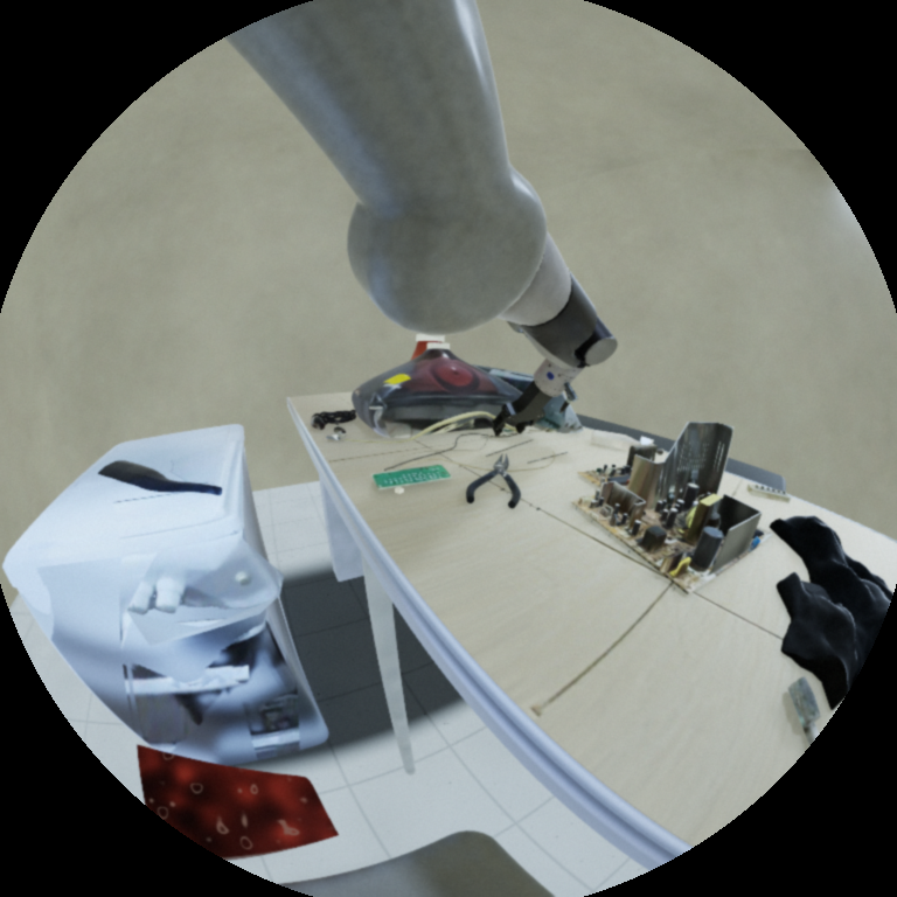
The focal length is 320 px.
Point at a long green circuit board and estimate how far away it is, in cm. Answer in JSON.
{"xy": [401, 480], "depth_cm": 37.9}
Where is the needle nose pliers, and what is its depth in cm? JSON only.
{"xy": [510, 484], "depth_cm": 37.8}
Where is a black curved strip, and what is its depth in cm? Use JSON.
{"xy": [126, 473], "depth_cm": 46.7}
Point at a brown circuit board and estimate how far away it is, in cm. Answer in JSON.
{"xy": [689, 537], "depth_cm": 24.7}
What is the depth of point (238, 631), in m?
0.40
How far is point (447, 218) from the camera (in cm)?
12.4
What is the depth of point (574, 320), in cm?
29.3
